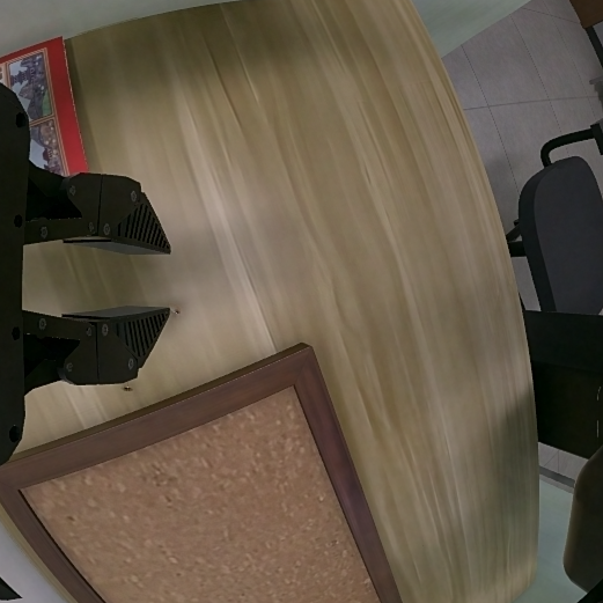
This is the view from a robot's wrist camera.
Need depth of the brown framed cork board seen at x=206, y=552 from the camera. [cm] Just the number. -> 28.0
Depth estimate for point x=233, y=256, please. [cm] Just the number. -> 29.2
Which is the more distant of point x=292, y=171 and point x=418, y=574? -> point x=418, y=574
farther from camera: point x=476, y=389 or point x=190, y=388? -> point x=476, y=389
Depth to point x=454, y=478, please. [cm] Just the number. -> 39.2
